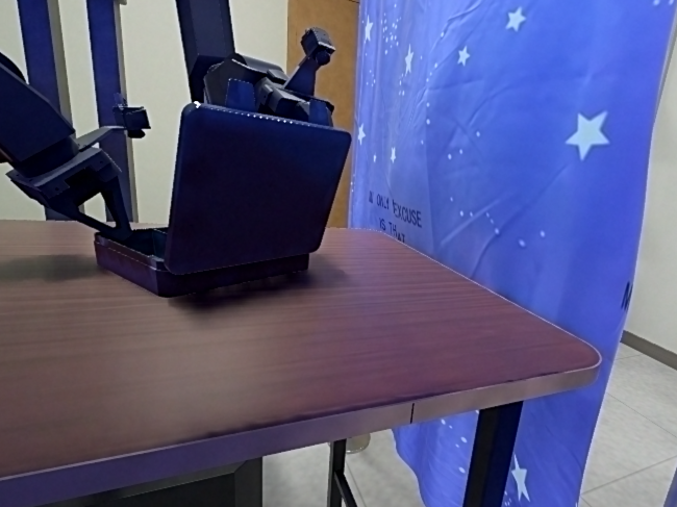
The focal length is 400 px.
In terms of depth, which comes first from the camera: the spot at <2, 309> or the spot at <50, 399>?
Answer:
The spot at <50, 399>
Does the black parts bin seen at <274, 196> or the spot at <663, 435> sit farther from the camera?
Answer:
The spot at <663, 435>
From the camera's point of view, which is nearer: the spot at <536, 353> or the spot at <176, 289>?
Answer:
The spot at <536, 353>
